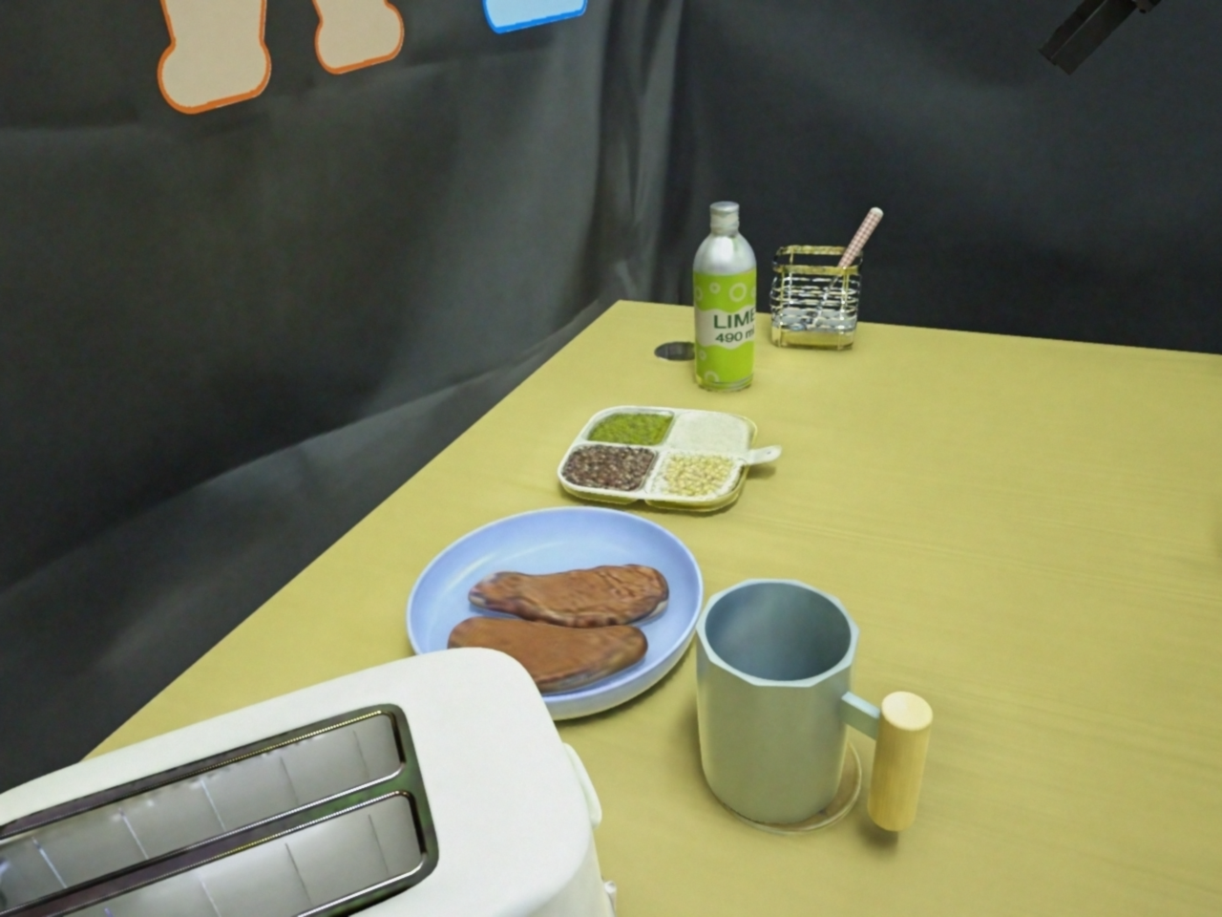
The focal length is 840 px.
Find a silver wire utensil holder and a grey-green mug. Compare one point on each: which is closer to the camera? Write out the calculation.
Silver wire utensil holder: at (833, 321), depth ≈ 104.3 cm
Grey-green mug: at (758, 668), depth ≈ 49.7 cm
Compare the depths: 49.7 < 104.3
Closer to the camera: grey-green mug
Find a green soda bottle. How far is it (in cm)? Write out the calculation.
Position in the image: (736, 261)
Edge pixels: (724, 230), (724, 391)
Span in the image = 391 − 230 = 161 px
Actual span ≈ 17.0 cm
Depth = focal length × actual span ÷ span in the image = 840 × 17.0 ÷ 161 = 88.7 cm
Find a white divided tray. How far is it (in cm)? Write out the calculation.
Position in the image: (644, 463)
Edge pixels: (568, 450), (750, 465)
Span in the image = √((750 − 568)² + (465 − 450)²) = 183 px
Actual span ≈ 17.3 cm
Depth = focal length × actual span ÷ span in the image = 840 × 17.3 ÷ 183 = 79.4 cm
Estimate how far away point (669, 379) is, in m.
0.957
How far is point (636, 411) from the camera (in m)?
0.860
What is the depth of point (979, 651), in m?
0.560
